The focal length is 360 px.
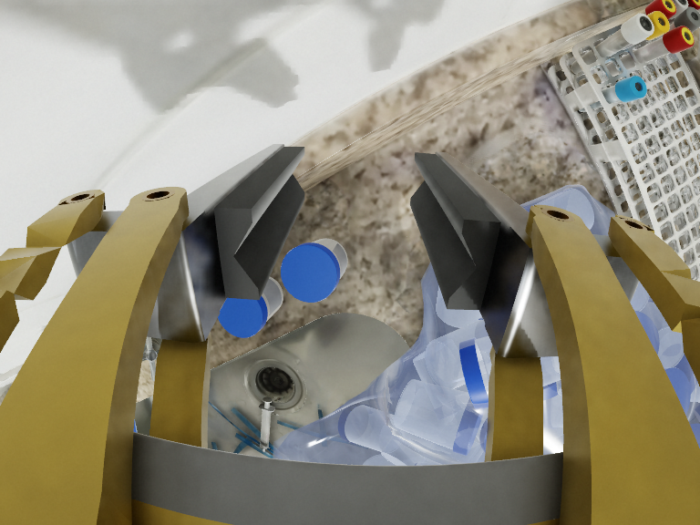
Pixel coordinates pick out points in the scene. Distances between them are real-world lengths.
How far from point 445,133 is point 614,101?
14.3 cm

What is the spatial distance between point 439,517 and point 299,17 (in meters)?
0.13

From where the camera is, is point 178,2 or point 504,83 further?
point 504,83

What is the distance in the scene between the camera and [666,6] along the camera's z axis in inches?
5.04

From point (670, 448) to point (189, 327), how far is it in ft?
0.22

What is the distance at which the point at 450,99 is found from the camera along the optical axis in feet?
0.80

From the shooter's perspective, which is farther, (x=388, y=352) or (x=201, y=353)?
(x=388, y=352)

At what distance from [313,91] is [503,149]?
184 millimetres

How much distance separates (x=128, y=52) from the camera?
0.234 ft

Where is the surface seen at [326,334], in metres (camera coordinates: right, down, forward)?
(-0.034, 0.106, 0.524)

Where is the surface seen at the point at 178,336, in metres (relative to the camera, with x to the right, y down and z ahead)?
(-0.032, 0.014, 0.061)

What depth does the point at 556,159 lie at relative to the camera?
0.890ft

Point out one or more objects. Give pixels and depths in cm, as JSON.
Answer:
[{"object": "red capped tube", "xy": [653, 50], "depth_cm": 16.4}, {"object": "white capped tube", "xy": [617, 45], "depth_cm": 17.0}]

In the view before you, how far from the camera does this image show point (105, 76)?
0.240 feet

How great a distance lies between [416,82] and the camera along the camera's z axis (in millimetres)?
216

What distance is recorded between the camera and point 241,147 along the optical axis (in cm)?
19.1

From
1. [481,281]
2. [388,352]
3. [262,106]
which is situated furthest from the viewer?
[388,352]

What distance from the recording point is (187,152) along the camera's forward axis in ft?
0.51
